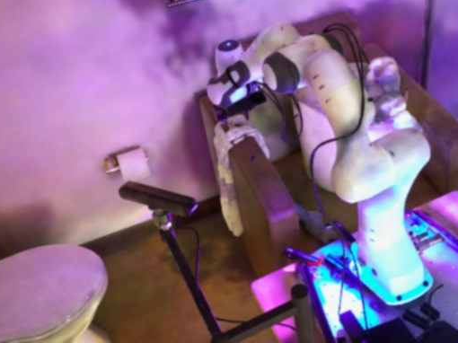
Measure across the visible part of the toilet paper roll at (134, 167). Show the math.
Physical size ≈ 11.6 cm
Opposite edges: (129, 151), (138, 180)
Size in the image = √((138 − 129)² + (180 − 151)²) = 30 px
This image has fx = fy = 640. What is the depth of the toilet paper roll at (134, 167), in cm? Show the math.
Depth = focal length × physical size ÷ size in the image = 640 × 11.6 ÷ 30 = 247.5 cm
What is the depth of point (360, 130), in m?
1.433
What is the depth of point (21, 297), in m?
2.119
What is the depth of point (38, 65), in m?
2.192
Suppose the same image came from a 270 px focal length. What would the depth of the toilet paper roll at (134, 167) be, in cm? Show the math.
Depth = focal length × physical size ÷ size in the image = 270 × 11.6 ÷ 30 = 104.4 cm
